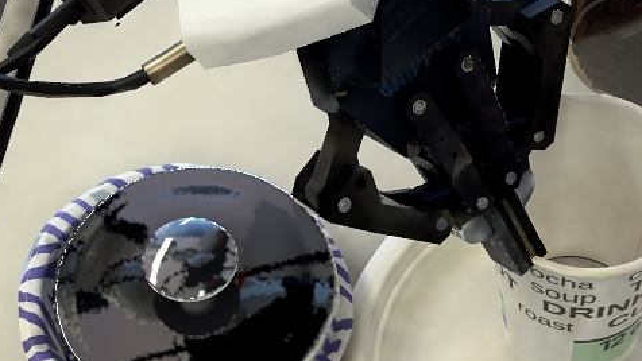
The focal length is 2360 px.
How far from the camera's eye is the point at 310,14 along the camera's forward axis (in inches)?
29.75

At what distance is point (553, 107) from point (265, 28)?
0.18 metres

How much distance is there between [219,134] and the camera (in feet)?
3.83

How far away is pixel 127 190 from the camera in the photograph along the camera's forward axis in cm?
108.9

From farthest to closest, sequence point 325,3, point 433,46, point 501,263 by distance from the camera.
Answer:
point 501,263
point 433,46
point 325,3

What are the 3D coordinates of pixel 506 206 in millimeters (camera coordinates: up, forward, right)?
(-10, 911, 72)

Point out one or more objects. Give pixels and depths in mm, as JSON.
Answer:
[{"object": "shiny lid", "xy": [243, 280], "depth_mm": 1058}]

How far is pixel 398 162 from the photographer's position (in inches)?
45.40

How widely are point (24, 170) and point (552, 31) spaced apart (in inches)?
14.13

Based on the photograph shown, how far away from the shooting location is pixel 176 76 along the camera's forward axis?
3.898ft

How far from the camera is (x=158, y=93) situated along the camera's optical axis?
1182 millimetres

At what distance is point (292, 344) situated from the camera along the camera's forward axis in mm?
1042

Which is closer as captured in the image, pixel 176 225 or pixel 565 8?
pixel 565 8

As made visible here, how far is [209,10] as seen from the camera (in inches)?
30.30

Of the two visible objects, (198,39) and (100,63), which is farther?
(100,63)

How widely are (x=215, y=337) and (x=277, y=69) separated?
193 millimetres

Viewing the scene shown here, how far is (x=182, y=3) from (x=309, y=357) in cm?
30.0

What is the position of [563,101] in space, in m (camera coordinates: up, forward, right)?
(0.032, 0.970, 0.100)
